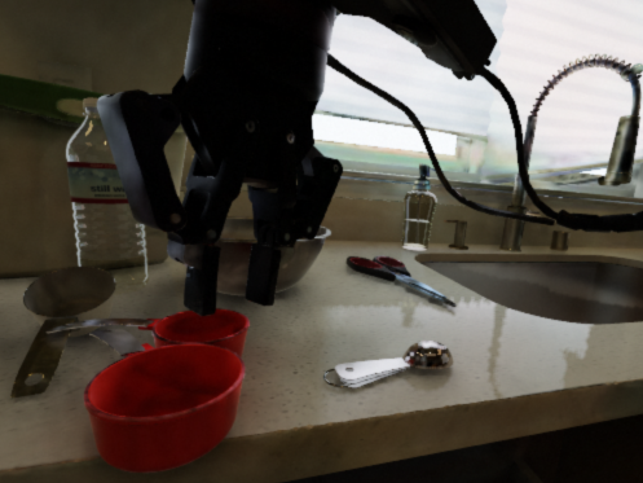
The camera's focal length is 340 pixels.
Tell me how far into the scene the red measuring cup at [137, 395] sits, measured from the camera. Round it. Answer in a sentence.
As far as I can tell, the red measuring cup at [137, 395] is 0.22 m from the camera.

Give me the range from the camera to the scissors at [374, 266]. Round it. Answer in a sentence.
The camera sees the scissors at [374, 266] at a depth of 0.56 m.

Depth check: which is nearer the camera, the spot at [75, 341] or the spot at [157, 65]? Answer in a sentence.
Of the spot at [75, 341] and the spot at [157, 65], the lower depth value goes to the spot at [75, 341].

